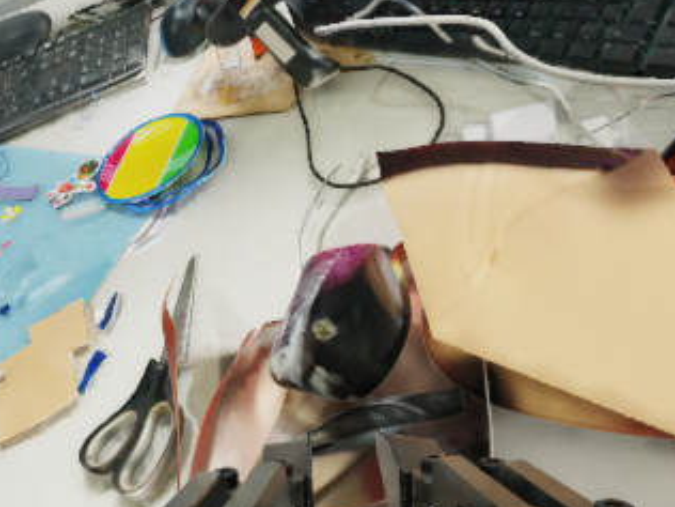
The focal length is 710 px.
> Please determine how far apart the tan card at <532, 227> and the teal cutting mat at <39, 272> are.
0.442 meters.
> Based on this photo, what's the distance between the point at <592, 187> and the rounded glossy packet at <319, 343>?
0.158 meters.
> Does the rounded glossy packet at <319, 343> lie beyond 0.5 meters of the camera? Return a boolean.
False
> Is it the case that the point at <541, 86> is closer to the camera than the point at <582, 490>? Return a boolean.
False
